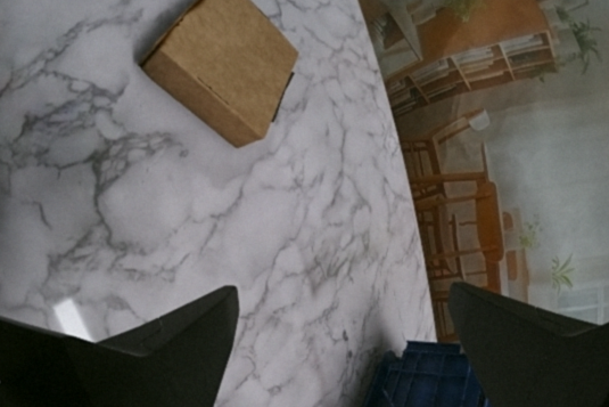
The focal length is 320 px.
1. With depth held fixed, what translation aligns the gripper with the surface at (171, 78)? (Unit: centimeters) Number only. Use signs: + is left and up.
(+10.5, +9.7)
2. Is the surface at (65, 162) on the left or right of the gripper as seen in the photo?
left
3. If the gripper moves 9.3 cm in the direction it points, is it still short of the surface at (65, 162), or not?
no
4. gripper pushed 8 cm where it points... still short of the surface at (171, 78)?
yes
